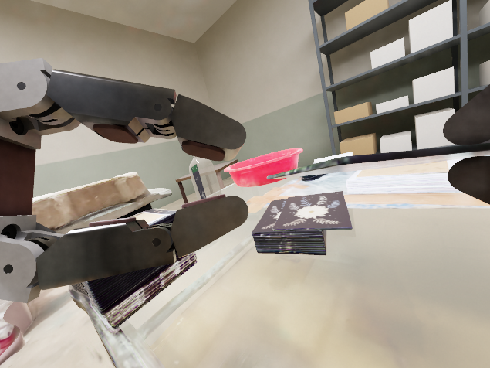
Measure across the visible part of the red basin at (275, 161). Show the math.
Actual size ~ 32.7 cm
Opposite edges: (232, 177), (297, 161)
Apparent size = sqrt((297 - 232)**2 + (177 - 161)**2) = 67 px
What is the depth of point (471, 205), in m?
0.34
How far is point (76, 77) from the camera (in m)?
0.12
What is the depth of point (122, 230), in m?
0.11
